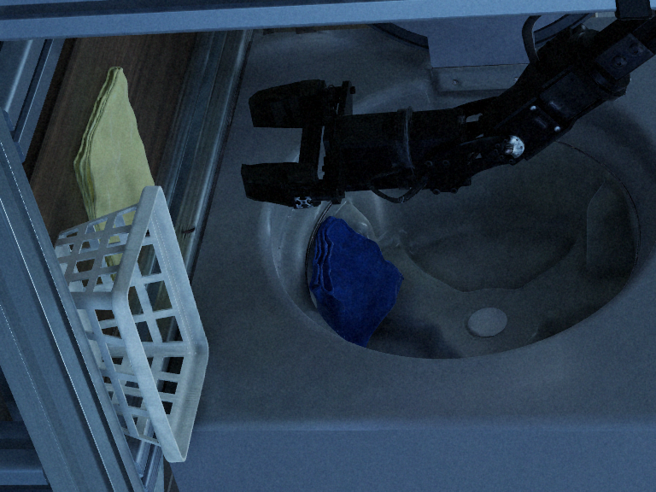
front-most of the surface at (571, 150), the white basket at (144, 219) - the white basket at (144, 219)
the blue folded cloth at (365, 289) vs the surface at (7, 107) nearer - the surface at (7, 107)
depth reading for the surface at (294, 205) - 155 cm
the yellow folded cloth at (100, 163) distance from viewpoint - 155 cm
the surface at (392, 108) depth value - 174 cm
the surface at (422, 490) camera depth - 156 cm
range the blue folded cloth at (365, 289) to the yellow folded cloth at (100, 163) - 24 cm
